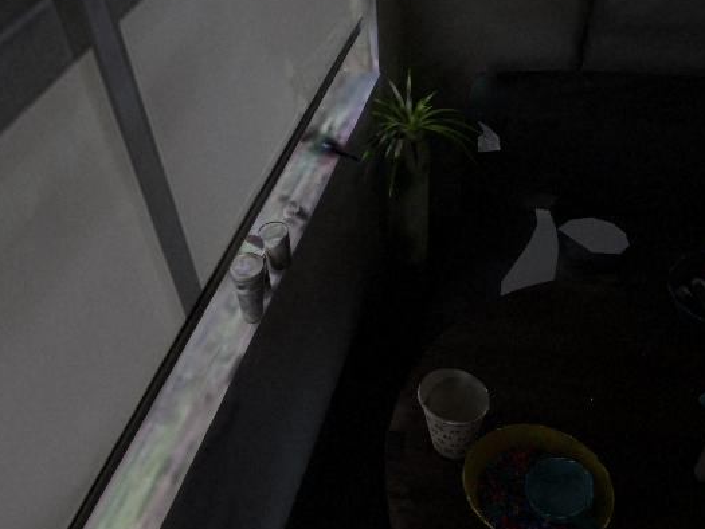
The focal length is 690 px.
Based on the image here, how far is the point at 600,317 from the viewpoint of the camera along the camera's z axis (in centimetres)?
121.9

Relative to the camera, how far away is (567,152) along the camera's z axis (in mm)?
2291

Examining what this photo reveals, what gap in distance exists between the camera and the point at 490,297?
86.84 inches

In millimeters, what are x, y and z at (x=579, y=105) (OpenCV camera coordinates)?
(672, -486, 2230)

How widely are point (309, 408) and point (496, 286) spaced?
696 millimetres

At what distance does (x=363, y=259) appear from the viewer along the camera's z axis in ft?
7.827

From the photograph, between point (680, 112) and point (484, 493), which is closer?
point (484, 493)

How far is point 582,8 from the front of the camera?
2.298 metres

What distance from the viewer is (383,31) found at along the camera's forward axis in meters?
2.205

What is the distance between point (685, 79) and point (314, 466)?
5.249 feet

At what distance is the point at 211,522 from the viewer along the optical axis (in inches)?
55.86

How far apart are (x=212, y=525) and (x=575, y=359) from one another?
793 mm

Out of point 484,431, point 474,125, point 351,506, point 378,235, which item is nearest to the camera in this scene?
point 484,431

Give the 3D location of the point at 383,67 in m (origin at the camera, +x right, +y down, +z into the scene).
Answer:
(0.094, -0.642, 2.272)

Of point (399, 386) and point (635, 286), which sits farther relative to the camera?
point (399, 386)

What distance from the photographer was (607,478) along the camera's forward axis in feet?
3.107

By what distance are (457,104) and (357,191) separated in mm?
694

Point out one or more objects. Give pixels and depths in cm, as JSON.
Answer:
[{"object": "green plant", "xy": [408, 171], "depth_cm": 228.9}, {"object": "mottled cup", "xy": [245, 286], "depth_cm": 140.3}, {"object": "teal utensil", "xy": [560, 485], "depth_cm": 97.1}, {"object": "tall cup", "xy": [459, 414], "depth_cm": 106.7}]
